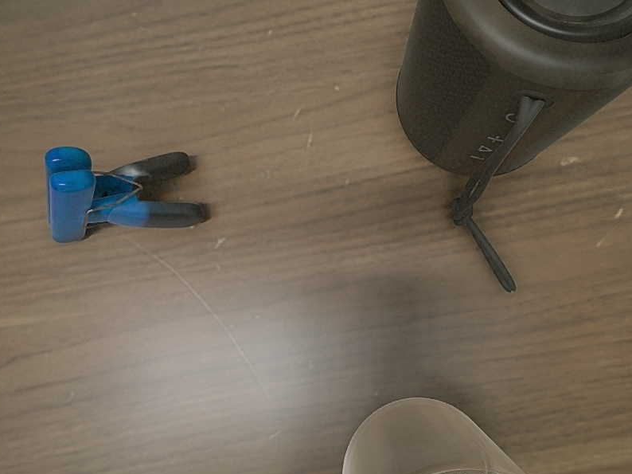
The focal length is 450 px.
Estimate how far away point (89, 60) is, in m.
0.226
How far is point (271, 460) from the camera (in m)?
0.209
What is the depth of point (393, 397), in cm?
21.1
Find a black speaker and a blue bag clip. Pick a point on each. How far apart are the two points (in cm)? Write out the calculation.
Black speaker: pixel (567, 54), depth ≈ 11.8 cm
Blue bag clip: pixel (88, 198), depth ≈ 16.7 cm
Gap in the image plane ≈ 15.8 cm
Depth gap = 16.7 - 11.8 = 4.9 cm
Straight-line distance = sqrt(gap in the image plane^2 + depth gap^2) = sqrt(15.8^2 + 4.9^2) = 16.5 cm
